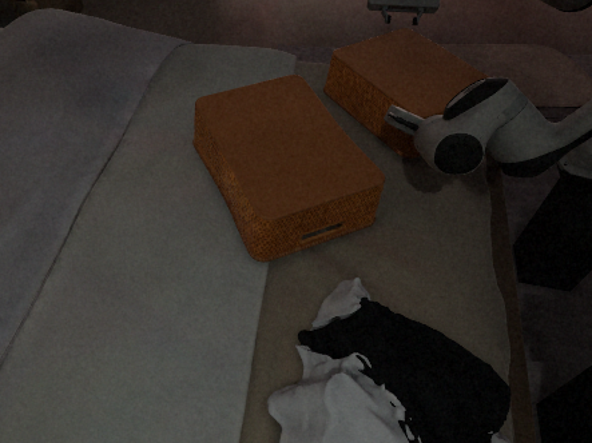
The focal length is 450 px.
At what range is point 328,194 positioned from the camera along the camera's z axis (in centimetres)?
86.0

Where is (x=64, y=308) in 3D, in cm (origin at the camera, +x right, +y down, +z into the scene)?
(-43.8, 16.4, 81.3)

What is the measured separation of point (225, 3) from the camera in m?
2.566

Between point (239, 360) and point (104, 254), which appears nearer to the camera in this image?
point (239, 360)

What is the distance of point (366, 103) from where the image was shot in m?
1.159

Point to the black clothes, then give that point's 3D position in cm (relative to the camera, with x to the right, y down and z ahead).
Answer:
[453, 379], at (23.1, 23.6, 73.9)

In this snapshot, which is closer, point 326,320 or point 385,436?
point 385,436

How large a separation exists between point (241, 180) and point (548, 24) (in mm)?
2313

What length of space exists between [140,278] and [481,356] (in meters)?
0.634

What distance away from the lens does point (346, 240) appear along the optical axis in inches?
38.09

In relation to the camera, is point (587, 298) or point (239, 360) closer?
point (239, 360)

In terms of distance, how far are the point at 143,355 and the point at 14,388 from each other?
8.71 inches

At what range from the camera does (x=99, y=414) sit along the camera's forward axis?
0.707 metres

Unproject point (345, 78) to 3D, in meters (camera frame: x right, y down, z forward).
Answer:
(0.123, -0.382, 1.193)

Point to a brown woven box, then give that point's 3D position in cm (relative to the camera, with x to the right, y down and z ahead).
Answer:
(269,140), at (-6.1, -17.0, 92.8)

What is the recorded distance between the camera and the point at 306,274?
91.3cm

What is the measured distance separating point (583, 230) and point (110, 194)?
3.884 ft

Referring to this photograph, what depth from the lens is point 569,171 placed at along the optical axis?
3.696 ft

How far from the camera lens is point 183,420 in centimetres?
71.1
